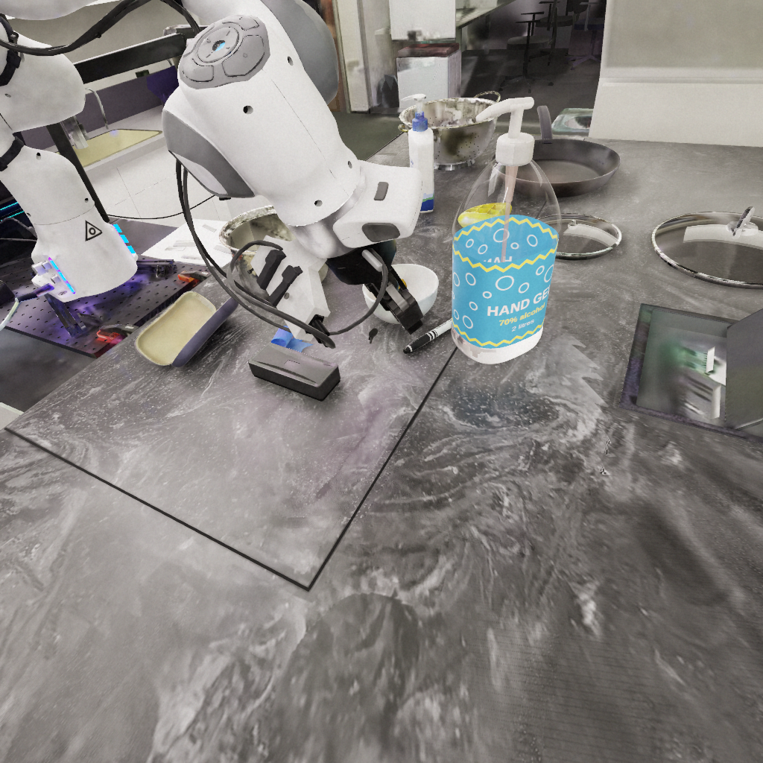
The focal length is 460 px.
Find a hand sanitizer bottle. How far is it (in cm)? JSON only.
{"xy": [510, 213], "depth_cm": 48.3}
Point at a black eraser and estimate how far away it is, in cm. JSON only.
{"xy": [308, 384], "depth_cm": 59.0}
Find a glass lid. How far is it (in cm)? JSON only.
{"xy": [701, 254], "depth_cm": 72.7}
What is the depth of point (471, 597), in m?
0.412
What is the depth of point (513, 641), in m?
0.383
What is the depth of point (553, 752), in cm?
33.1
